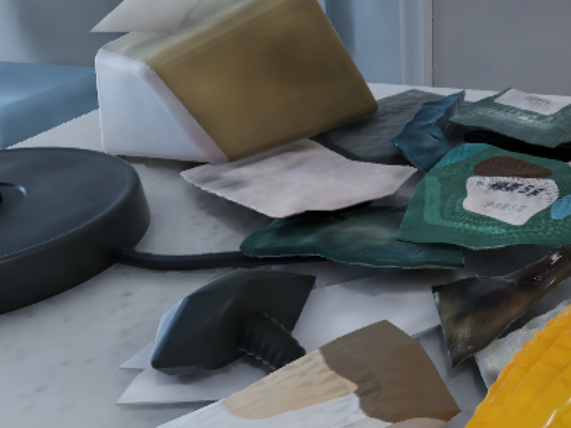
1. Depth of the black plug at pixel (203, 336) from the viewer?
20.5 cm
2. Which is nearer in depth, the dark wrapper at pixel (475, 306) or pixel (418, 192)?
the dark wrapper at pixel (475, 306)
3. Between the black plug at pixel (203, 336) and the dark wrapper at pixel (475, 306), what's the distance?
8.2 cm
